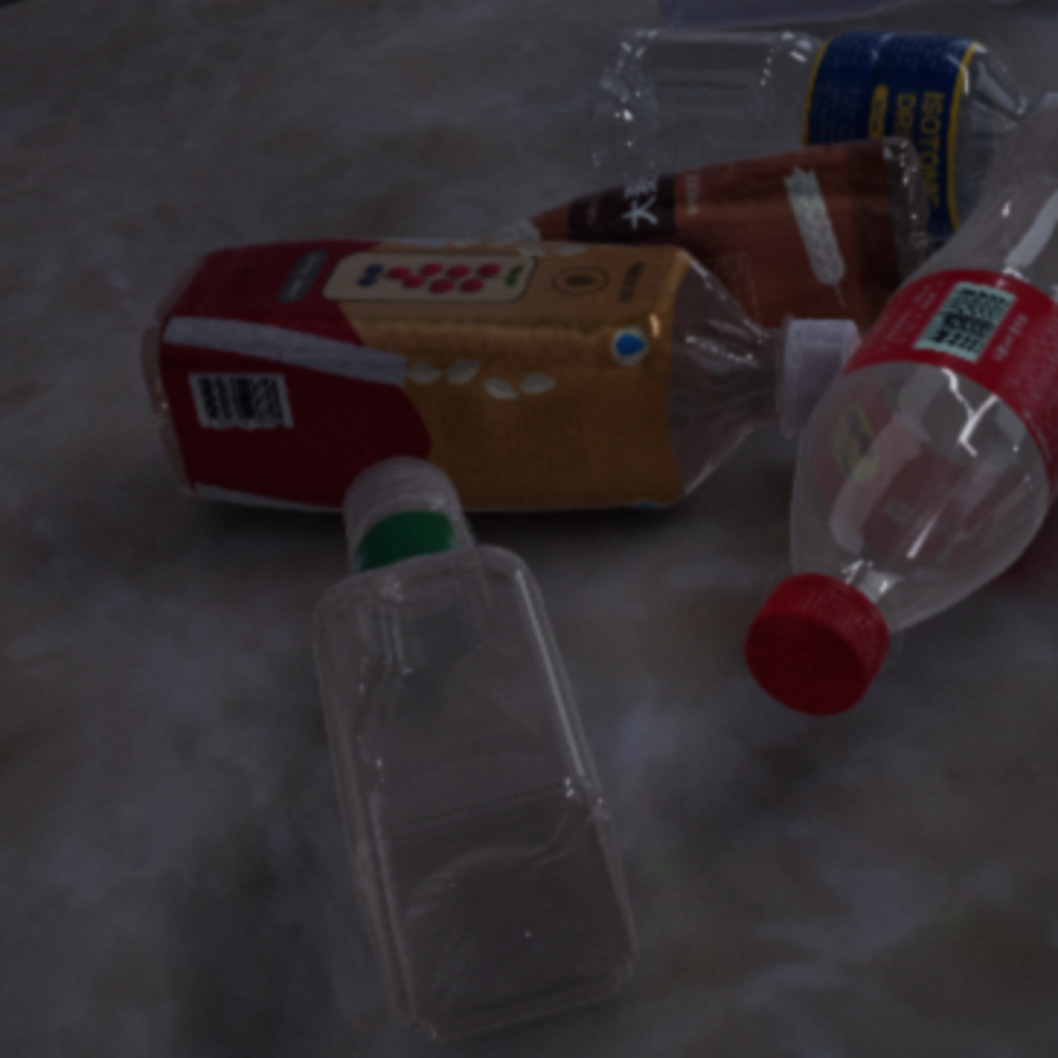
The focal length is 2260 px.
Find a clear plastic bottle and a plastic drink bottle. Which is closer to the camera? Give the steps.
Clear plastic bottle: at (446, 667), depth ~ 48.1 cm
Plastic drink bottle: at (483, 332), depth ~ 59.0 cm
Compare the depths: 48.1 < 59.0
Answer: clear plastic bottle
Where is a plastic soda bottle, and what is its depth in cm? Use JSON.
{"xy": [931, 388], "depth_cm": 53.1}
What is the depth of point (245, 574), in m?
0.623
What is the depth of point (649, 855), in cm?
50.4
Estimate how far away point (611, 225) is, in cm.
64.4
